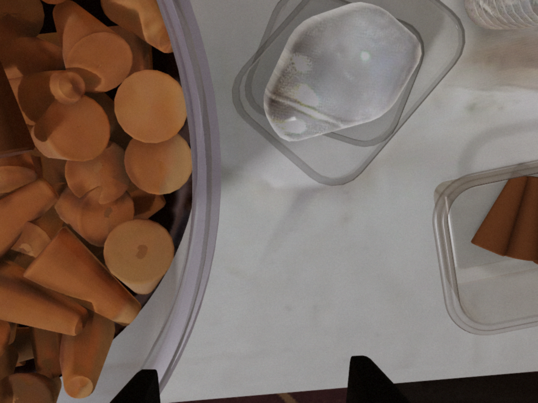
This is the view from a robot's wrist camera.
how far is the brown tapered cylinder @ (492, 225) away from the gripper tips
(Unit: centimeters)
21.7 centimeters
what move, relative to the hand itself, reaches the clear plastic container @ (394, 57)
(Unit: centimeters)
Right 5.6 centimeters / up 1.5 centimeters / forward 16.7 centimeters
Verify: TCP axis passes within 4 centimeters of the point at (50, 104).
No
Gripper needs to go left or right to reach the point at (123, 194)?
Left
10 centimeters forward along the gripper axis — would that still leave it short of the point at (43, 306)?
No
Left or right: where is the point at (43, 306) relative to the jaws?
Left
How far does the camera sit from the point at (123, 194) (centimeters)?
16.9 centimeters
